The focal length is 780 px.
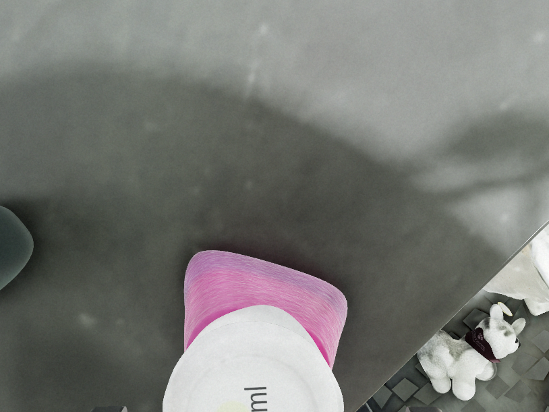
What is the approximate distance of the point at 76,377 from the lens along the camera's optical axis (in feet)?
0.889

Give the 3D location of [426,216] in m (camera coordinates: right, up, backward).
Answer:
(0.052, -0.004, -0.268)

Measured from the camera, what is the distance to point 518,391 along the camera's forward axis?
3.964ft

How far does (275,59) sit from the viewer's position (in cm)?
26.3

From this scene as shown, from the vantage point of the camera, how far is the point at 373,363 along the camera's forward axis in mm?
271

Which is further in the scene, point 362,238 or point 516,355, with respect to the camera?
point 516,355

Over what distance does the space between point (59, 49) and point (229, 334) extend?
13.9 cm

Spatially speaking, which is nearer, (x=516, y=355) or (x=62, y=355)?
(x=62, y=355)

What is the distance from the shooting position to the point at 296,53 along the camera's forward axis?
10.37 inches

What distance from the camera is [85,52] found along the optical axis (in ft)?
0.862

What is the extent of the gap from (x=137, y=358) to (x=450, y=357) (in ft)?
3.123

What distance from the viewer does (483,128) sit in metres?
0.266

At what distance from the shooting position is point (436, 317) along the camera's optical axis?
10.65 inches

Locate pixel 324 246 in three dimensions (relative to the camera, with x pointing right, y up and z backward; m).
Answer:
(0.017, -0.014, -0.268)

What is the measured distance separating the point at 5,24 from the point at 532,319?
108.3cm

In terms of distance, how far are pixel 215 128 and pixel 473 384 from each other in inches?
39.38

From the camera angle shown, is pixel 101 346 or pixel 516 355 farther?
pixel 516 355
